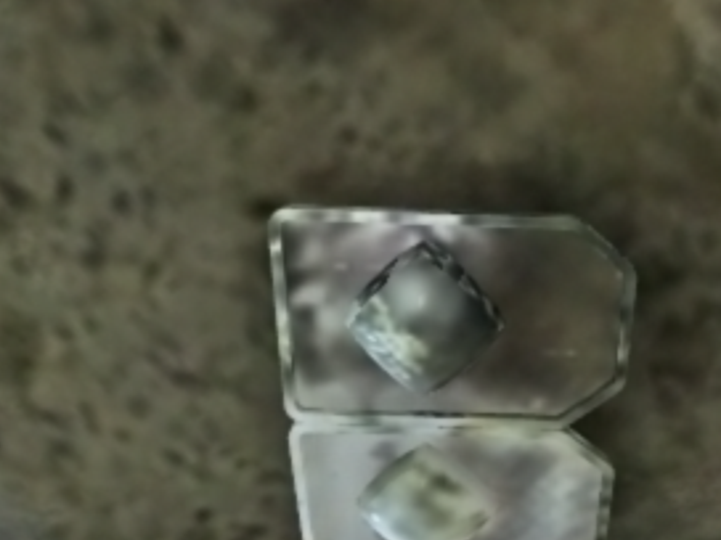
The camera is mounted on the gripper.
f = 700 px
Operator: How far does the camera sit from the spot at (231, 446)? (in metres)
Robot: 0.107 metres
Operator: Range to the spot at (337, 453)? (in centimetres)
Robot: 9.7 centimetres
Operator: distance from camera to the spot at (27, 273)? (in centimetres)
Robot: 10.3 centimetres
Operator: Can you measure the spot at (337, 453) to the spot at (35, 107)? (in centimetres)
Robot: 5.6 centimetres
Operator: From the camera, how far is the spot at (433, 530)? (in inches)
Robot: 3.7 inches
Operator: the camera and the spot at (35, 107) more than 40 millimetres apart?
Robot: Yep
